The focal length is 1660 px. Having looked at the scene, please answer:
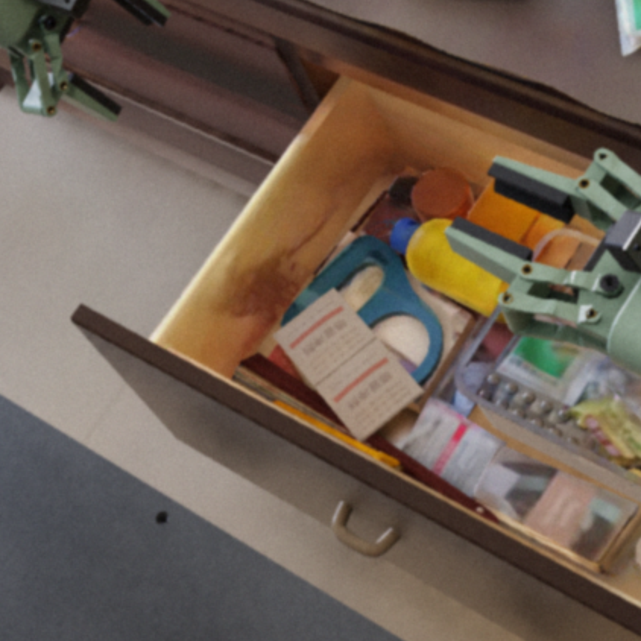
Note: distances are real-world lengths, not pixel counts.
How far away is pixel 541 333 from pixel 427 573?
0.408m

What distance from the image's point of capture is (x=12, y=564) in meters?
1.207

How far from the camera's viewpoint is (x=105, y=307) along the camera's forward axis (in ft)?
5.731

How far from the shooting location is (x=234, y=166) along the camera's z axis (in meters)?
1.647

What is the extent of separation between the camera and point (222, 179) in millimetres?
1709

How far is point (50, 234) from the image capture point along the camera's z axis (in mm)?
1816

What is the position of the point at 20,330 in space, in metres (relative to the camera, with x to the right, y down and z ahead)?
(-0.317, 0.010, 1.766)

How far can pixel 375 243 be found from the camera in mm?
1394

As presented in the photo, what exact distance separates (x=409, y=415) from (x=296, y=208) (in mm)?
195

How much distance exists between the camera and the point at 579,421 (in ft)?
4.074

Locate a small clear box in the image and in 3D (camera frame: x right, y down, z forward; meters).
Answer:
(573, 502), at (0.187, 0.133, 1.235)

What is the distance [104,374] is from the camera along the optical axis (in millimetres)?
1707

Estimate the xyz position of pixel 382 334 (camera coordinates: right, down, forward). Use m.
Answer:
(0.050, 0.011, 1.360)

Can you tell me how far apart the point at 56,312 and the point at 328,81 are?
528mm
